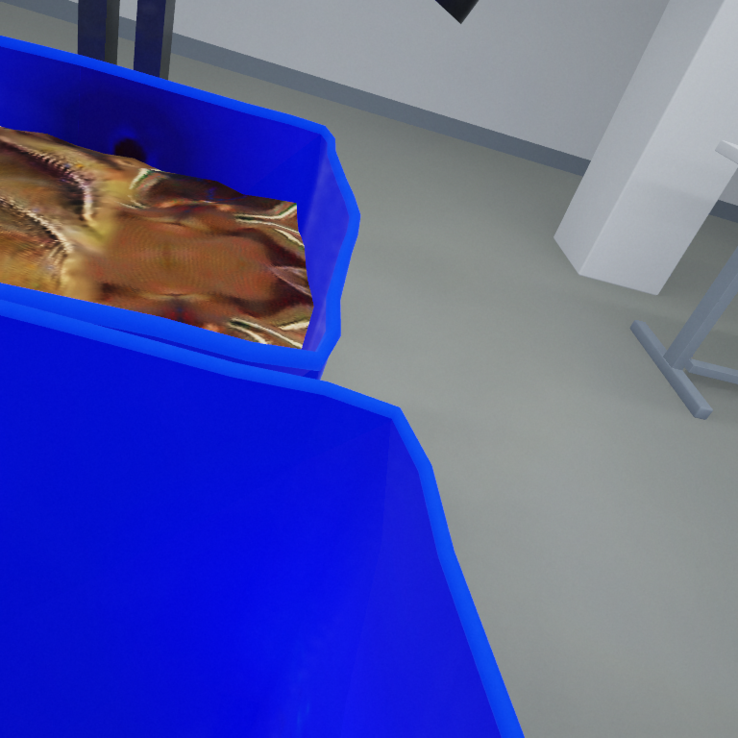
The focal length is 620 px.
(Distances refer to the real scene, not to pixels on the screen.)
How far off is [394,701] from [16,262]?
0.496 meters

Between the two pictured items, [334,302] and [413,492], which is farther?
[334,302]

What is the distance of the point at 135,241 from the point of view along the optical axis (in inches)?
25.86

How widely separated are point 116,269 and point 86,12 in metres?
0.704

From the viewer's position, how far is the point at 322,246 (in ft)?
2.301

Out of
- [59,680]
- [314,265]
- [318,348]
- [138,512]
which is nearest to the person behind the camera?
[318,348]

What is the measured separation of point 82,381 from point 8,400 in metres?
0.049

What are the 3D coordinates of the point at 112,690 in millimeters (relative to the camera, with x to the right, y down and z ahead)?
(-216, 271, 519)

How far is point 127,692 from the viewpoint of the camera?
51.9cm

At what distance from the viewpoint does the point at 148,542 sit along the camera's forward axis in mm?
422

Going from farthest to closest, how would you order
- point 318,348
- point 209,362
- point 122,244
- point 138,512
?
point 122,244
point 138,512
point 318,348
point 209,362

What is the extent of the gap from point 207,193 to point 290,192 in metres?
0.117

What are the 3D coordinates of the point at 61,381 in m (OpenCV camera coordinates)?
(-0.176, 0.007, 0.352)

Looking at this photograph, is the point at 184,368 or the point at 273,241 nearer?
the point at 184,368

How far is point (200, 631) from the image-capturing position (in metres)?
0.475

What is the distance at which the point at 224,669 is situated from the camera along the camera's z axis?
505 millimetres

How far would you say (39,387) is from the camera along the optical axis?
1.166 feet

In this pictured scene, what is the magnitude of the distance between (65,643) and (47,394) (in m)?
0.247

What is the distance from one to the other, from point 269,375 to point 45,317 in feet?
0.400

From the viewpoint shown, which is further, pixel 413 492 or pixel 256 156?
pixel 256 156

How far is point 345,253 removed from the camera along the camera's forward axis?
0.508 m

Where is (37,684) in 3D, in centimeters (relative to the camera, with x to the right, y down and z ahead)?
(-27.9, 26.6, 51.9)

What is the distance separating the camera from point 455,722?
255 mm
